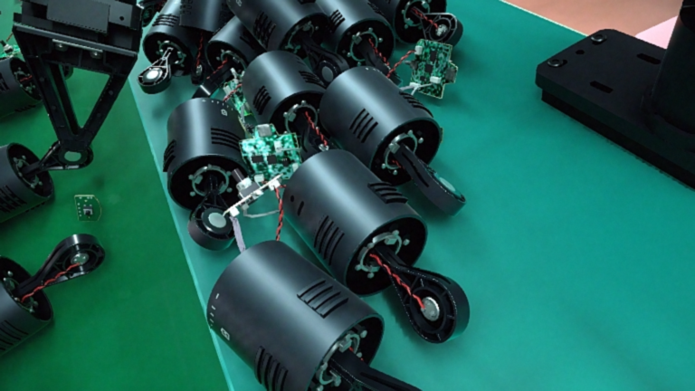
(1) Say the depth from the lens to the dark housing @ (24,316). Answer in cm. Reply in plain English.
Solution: That's 27 cm.
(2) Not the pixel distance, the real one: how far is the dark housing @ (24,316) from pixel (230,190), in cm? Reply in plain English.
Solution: That's roughly 14 cm.
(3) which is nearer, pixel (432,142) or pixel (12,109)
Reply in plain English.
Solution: Pixel (432,142).
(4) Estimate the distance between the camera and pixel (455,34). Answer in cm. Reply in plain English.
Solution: Approximately 34 cm.
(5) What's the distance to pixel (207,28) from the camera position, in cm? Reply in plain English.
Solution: Looks like 40 cm.
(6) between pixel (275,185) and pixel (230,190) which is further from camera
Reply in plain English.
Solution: My answer is pixel (230,190).
